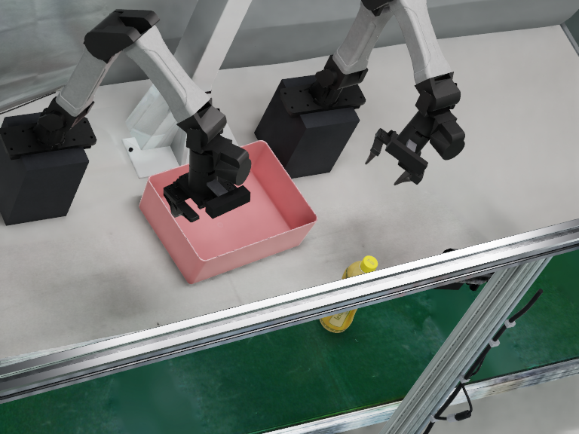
> What's the depth of pixel (309, 291) in this frame?
(A) 2.15 m
(B) 1.46 m
(C) 3.15 m
(D) 1.00 m
C
> Which of the two, pixel (180, 99) or pixel (7, 382), is further from the camera?
(A) pixel (180, 99)
(B) pixel (7, 382)
A
> Q: distance between pixel (48, 129) and pixel (283, 349)?
(A) 0.65 m
(B) 0.92 m
A
> So how far away from us is pixel (48, 129) in this picture?
(A) 0.98 m
(B) 4.08 m
(C) 2.00 m
(D) 0.48 m
B
> Could you tell me how far apart pixel (309, 291) and pixel (7, 382) really are?
(A) 2.95 m
(B) 0.53 m
(C) 1.67 m
(D) 0.94 m
B
> Check whether the distance from the camera to pixel (372, 163) is below 3 m.
(A) Yes
(B) No
B
> how far away is pixel (283, 349) from the camera in this shot
(A) 13.81 m
(B) 7.48 m
(C) 25.49 m
(D) 4.05 m
D
